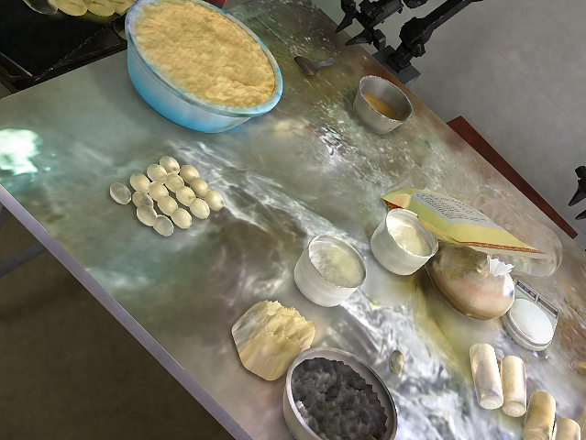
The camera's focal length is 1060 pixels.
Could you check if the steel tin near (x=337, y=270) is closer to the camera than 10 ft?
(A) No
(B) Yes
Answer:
B
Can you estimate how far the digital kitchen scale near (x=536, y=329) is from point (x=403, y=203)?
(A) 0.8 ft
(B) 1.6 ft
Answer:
B
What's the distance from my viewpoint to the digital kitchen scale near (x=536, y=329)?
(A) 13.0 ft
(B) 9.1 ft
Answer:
B
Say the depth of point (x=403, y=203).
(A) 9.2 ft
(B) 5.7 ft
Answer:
A
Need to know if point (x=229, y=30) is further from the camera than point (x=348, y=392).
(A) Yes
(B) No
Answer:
A
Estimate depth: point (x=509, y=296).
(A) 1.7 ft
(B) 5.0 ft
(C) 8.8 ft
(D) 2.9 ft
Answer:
C
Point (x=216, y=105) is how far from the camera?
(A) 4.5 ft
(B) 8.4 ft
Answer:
B
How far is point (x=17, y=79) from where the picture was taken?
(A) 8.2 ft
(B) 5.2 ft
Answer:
A
